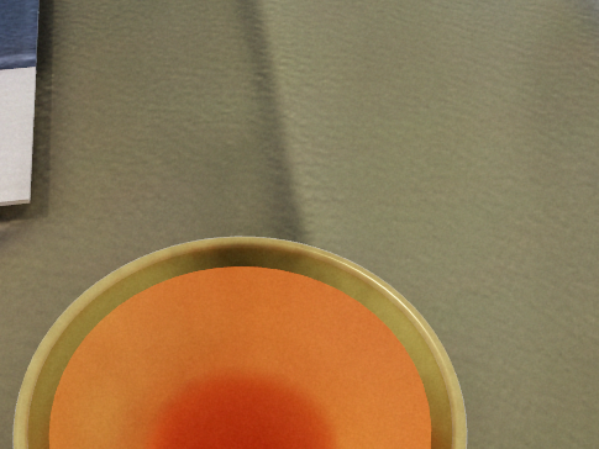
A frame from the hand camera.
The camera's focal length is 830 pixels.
how far is point (515, 102) from point (392, 386) in real life
(in centimetres) -> ~15.7 cm
I need to know which is nearer the camera, point (392, 386) or point (115, 106). -> point (392, 386)
Is point (586, 296) more distant from the camera than 7.6 cm? (yes/no) -> yes
How far from point (115, 106) is point (586, 296)? (in centimetres) -> ~11.7 cm
Report the point-to-point distance between point (493, 222) and point (539, 9). (in centimetres) -> ~8.8 cm
What's the depth of point (539, 9) in this frame? (in centimetres) -> ~24.2 cm
what depth is point (515, 102) at
(in centimetres) -> ~21.2 cm
